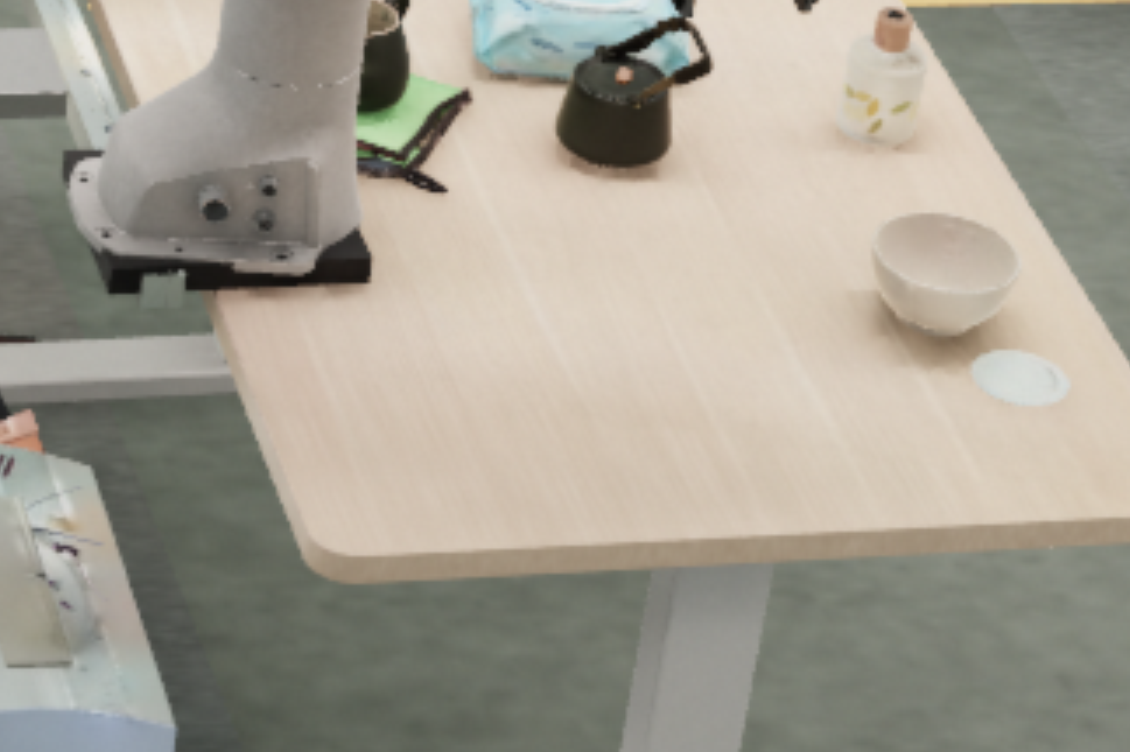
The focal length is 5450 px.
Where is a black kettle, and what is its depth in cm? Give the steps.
Location: (606, 120)
Opposite edges: (580, 60), (671, 109)
Apparent size = sqrt((671 - 580)**2 + (109 - 60)**2) = 103 px
True size ~ 8.6 cm
Depth = focal length * true size / apparent size = 5450 * 8.6 / 103 = 455.0 cm
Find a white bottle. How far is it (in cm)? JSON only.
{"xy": [893, 103], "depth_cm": 442.8}
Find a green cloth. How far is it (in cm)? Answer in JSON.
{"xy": [400, 138], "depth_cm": 432.2}
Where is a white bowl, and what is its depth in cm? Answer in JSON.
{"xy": [963, 271], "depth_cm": 425.9}
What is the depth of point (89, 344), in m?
5.35
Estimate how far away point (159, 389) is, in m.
5.33
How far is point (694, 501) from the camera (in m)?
3.96
